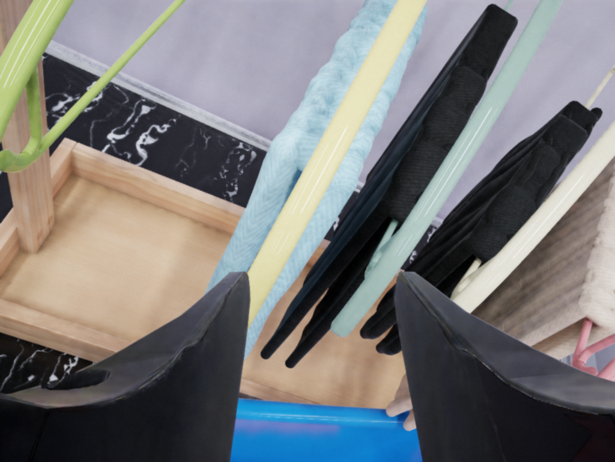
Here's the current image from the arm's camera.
Input: What depth would a depth sensor at the camera report for the yellow hanger at (357, 92)? Roughly is fine. Reply in plain English.
Output: 19 centimetres.
Input: What's the 3D distance the lime green hanger at (24, 63) to the yellow hanger at (357, 92)? Roughly is fine. Reply in plain English.
Output: I'd say 12 centimetres.
Input: Looking at this photo, what's the depth of the cream hanger at (489, 281)? Roughly is fine. Reply in plain English.
Output: Roughly 26 centimetres.
